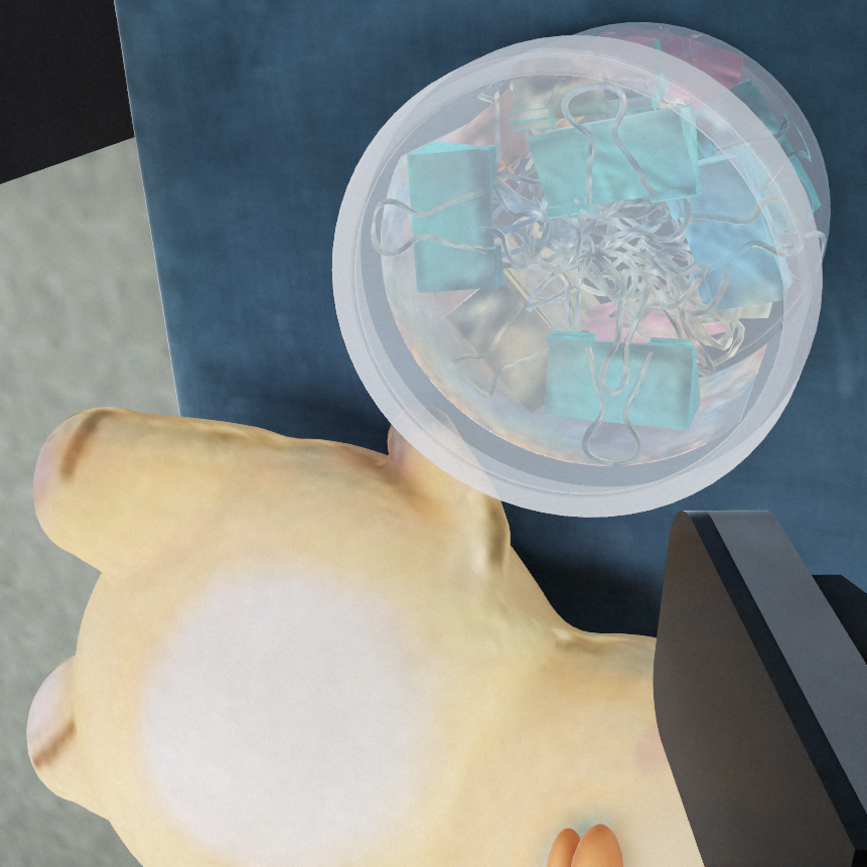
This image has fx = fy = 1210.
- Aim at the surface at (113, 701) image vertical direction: down
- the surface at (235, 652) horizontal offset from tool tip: left 20 millimeters
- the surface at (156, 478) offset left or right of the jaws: left 39 millimeters
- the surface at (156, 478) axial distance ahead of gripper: 166 millimeters
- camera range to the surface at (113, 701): 294 millimeters
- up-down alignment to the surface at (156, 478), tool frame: down 83 millimeters
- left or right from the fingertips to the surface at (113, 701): left
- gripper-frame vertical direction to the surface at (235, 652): down
